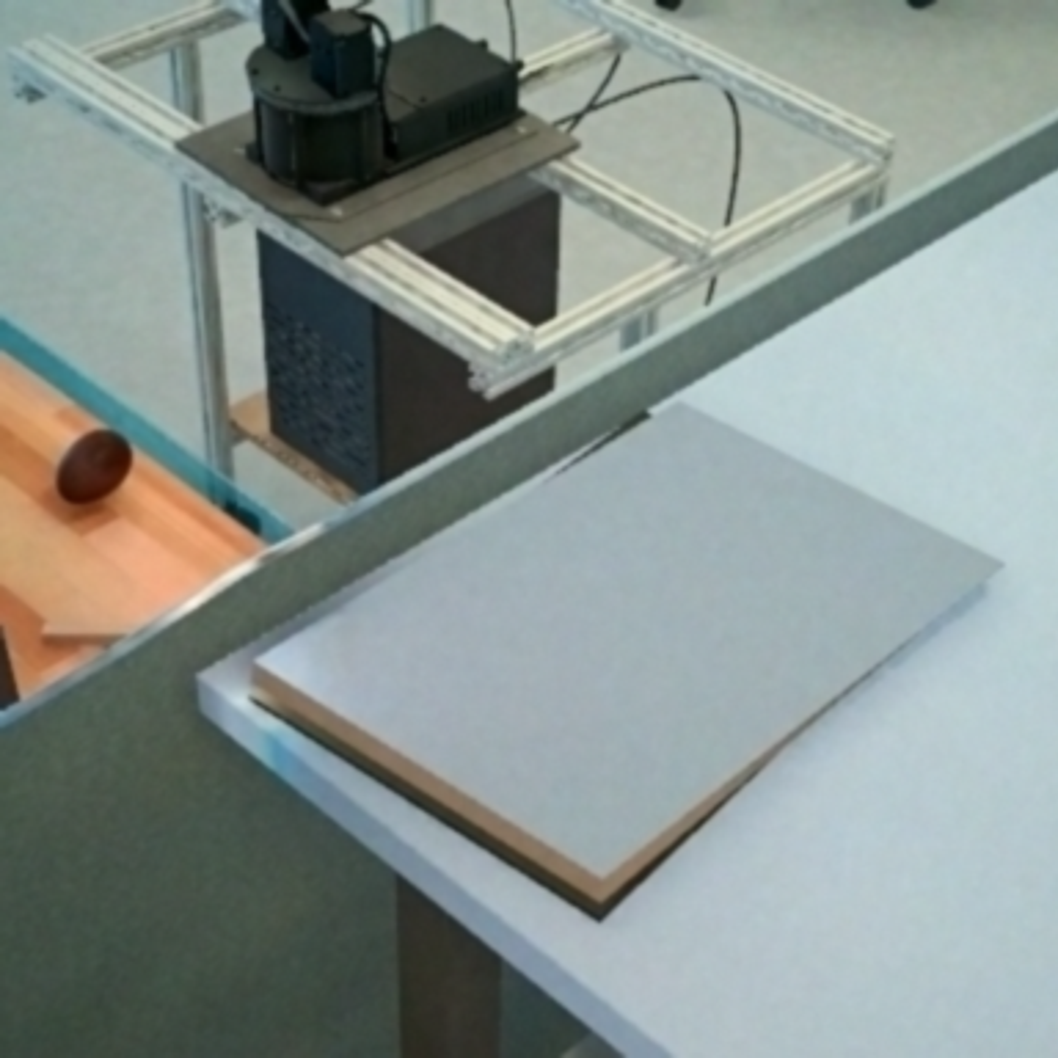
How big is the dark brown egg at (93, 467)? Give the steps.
Real size: about 5.4 cm
Edges: (63, 498), (123, 438)
Size in pixels = sqrt((123 - 63)^2 + (498 - 438)^2) = 85 px
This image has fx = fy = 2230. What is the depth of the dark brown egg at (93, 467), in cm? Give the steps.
Distance from the camera = focal length * real size / size in pixels = 2230 * 5.4 / 85 = 141.7 cm
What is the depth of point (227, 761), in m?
1.175
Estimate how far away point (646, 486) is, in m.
1.167
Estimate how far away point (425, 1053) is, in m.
1.188
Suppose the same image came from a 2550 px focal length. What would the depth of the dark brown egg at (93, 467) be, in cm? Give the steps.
Distance from the camera = focal length * real size / size in pixels = 2550 * 5.4 / 85 = 162.0 cm
